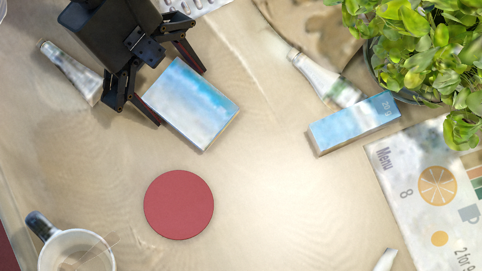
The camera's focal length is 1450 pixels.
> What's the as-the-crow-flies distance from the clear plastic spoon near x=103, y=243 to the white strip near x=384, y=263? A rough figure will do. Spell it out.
thirty-seven centimetres
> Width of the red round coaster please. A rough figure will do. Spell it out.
nine centimetres
